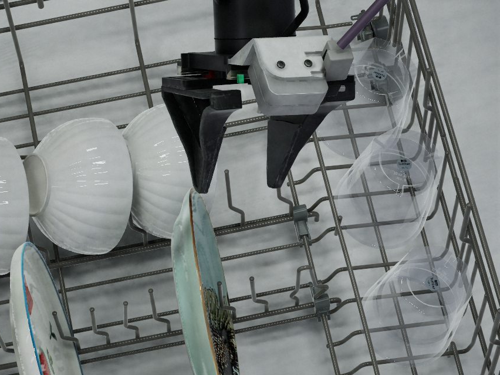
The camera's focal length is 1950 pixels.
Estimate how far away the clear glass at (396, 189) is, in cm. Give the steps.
Actual size ~ 8.0 cm
Endpoints: (346, 172), (431, 202)
Apparent size = sqrt((431 - 346)**2 + (202 - 172)**2) = 90 px
Depth = focal length * actual size / apparent size = 1950 * 8.0 / 90 = 173.3 cm
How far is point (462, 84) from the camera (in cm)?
181.1
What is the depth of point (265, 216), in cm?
176.4
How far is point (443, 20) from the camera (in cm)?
183.8
